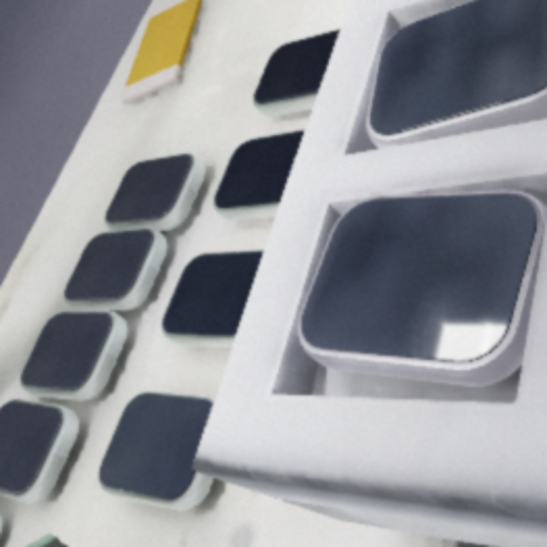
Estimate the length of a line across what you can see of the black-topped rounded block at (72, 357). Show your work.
Actual span ≈ 3.6 cm
Opposite edges: (56, 397), (92, 311)
Apparent span = √((92 - 56)² + (397 - 311)²) = 93 px
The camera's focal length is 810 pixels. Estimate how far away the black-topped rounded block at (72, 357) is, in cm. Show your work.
Depth = focal length · actual span / apparent span = 810 · 3.6 / 93 = 31.4 cm
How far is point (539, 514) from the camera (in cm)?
11.5
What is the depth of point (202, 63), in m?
0.414
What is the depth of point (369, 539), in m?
0.220
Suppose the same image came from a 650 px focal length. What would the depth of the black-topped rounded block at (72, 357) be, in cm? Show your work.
Depth = focal length · actual span / apparent span = 650 · 3.6 / 93 = 25.2 cm
